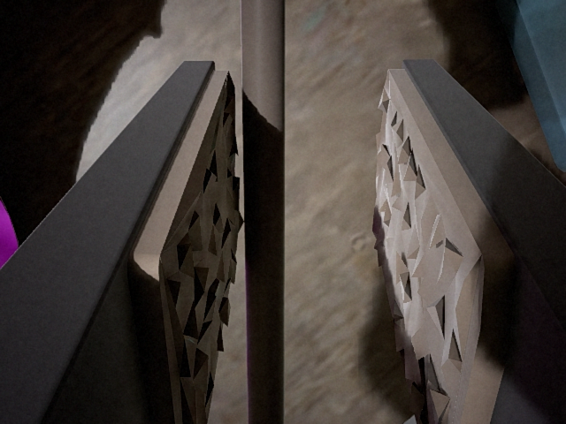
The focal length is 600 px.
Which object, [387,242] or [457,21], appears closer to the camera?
[387,242]

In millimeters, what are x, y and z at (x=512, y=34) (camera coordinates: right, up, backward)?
(73, 57, -192)

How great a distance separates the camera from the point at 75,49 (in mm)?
198

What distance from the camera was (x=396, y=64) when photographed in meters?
0.199

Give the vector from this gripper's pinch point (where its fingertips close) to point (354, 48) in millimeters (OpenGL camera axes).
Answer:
(20, 47, -116)

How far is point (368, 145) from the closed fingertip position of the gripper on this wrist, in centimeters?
12.4

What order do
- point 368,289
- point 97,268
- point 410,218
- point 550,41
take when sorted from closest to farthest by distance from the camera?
point 97,268
point 410,218
point 550,41
point 368,289

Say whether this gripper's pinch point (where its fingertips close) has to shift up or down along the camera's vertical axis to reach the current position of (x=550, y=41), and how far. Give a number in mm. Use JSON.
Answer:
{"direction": "up", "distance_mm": 45}

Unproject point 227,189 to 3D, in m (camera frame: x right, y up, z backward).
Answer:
(-0.007, 0.003, -0.071)

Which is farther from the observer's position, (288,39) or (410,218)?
(288,39)

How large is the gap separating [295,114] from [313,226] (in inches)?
1.52

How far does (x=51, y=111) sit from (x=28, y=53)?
2.0cm

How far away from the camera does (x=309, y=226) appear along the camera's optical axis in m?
0.206

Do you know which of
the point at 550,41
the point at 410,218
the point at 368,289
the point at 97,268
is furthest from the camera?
the point at 368,289

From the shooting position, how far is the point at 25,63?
0.199 m

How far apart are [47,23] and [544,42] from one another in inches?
6.23

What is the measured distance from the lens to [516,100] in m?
0.201

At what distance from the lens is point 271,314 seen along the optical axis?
0.264 feet

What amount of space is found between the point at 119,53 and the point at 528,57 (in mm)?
132

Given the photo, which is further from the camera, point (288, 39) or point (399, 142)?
point (288, 39)

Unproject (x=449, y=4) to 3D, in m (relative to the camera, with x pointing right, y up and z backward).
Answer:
(0.055, 0.068, -0.197)

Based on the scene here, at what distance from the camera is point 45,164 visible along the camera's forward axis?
0.203 metres

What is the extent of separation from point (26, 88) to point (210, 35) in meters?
0.064

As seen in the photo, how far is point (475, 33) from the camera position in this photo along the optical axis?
0.198m

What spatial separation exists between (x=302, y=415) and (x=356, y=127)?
0.104m

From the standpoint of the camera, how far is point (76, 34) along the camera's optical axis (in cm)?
19.8

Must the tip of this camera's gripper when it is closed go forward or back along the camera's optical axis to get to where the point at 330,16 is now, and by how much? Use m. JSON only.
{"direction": "forward", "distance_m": 0.115}
